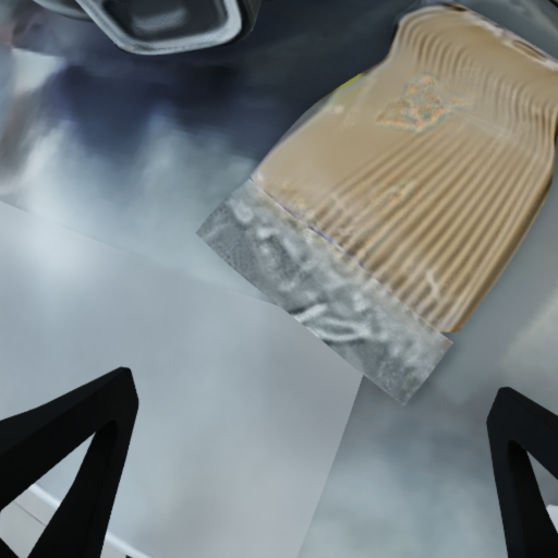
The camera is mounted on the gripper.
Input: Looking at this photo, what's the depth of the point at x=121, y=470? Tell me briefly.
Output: Depth: 10.1 cm.
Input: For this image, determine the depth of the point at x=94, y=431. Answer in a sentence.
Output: The depth is 8.8 cm.
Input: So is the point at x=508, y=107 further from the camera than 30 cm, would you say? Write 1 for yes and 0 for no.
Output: 0
